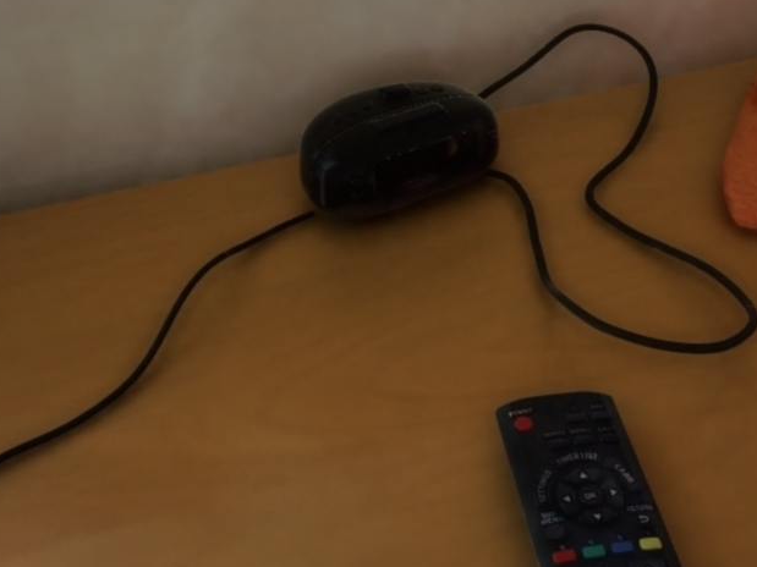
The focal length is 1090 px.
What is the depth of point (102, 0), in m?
0.549
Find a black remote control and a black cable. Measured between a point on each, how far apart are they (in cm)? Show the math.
Black remote control: at (576, 440), depth ≈ 43.2 cm
Black cable: at (107, 400), depth ≈ 47.1 cm
Gap in the image plane ≈ 19.8 cm
Depth gap = 47.1 - 43.2 = 3.9 cm
Distance = √(gap in the image plane² + depth gap²) = √(19.8² + 3.9²) = 20.2 cm
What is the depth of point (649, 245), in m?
0.553
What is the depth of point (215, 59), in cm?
59.2
